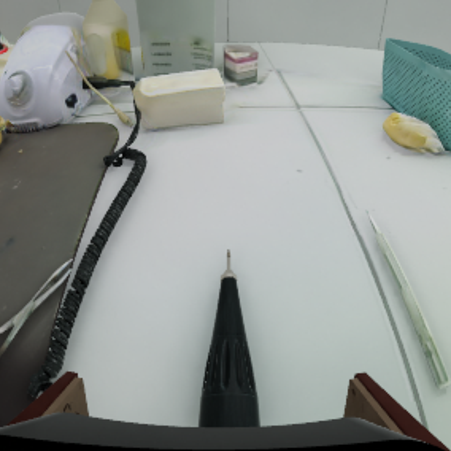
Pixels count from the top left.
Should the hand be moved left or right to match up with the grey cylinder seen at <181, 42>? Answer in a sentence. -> To line up with the grey cylinder seen at <181, 42>, the gripper must shift left.
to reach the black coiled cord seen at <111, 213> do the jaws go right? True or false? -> False
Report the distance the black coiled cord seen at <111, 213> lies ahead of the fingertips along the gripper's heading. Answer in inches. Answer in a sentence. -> Ignoring sideways offset, the black coiled cord seen at <111, 213> is ahead of the fingertips along the gripper's pointing direction by 5.8 inches.
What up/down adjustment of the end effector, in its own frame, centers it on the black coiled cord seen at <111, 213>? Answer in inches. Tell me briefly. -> Shift 2.2 inches up.
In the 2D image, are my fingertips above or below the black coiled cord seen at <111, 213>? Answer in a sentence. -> The fingertips appear below the black coiled cord seen at <111, 213> in the 2D image.
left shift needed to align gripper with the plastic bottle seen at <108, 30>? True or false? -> True
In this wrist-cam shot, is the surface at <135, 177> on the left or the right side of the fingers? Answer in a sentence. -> For alignment with the surface at <135, 177>, the direction of travel is left.
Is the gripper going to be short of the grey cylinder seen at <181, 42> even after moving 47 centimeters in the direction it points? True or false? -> False
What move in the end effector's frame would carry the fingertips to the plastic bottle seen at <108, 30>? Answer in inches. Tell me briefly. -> Move 4.9 inches left, 10.2 inches up and 9.6 inches forward.
